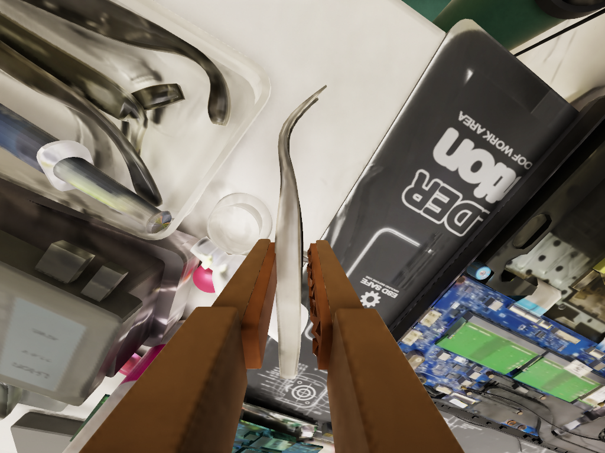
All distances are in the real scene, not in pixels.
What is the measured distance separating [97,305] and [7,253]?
0.035m

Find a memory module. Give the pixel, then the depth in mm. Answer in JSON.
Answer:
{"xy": [491, 353], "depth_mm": 132}

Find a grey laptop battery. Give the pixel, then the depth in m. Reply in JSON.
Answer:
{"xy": [44, 321], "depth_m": 0.070}

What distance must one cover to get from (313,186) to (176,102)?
0.085 m

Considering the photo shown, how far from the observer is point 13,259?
2.49 inches

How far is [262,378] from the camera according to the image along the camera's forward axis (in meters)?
0.167

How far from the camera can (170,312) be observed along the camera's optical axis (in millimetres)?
113

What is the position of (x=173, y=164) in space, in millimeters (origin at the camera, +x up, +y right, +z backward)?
(37, -76, -103)

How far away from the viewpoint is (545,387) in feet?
0.475

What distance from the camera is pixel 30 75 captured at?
0.078 m

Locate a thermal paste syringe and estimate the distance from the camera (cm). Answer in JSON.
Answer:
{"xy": [25, 139], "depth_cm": 8.0}

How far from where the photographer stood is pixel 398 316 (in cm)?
13.9

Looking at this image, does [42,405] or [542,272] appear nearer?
[542,272]

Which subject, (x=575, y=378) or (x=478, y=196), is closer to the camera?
(x=478, y=196)

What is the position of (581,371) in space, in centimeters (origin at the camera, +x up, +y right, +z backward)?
(-11.4, 22.0, -13.8)

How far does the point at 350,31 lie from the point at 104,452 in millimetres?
139

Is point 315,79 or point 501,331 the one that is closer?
point 315,79

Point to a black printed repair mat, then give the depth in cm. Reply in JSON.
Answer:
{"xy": [488, 109], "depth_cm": 9.4}

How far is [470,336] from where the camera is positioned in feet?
0.413

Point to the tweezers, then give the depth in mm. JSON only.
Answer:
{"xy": [290, 348], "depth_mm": 77}

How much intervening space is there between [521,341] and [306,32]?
0.240 metres

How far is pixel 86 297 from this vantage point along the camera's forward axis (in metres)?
0.068
